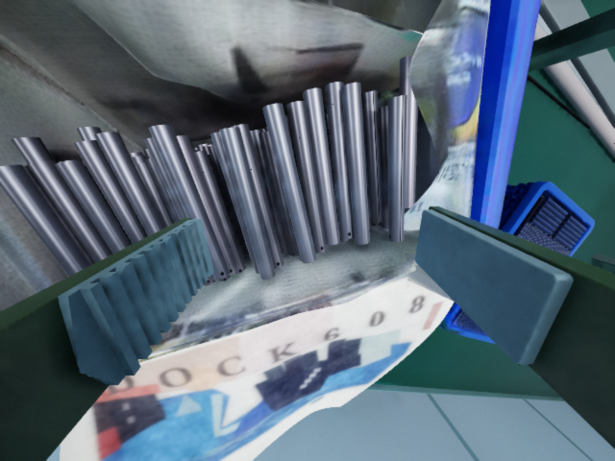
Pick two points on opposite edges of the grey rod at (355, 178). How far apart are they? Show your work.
Actual span ≈ 13.9 cm
Endpoints: (350, 83), (360, 244)
Apparent span = √((360 − 350)² + (244 − 83)²) = 161 px
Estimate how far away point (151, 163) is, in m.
0.18
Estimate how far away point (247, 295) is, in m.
0.21
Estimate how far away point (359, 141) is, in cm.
17.5
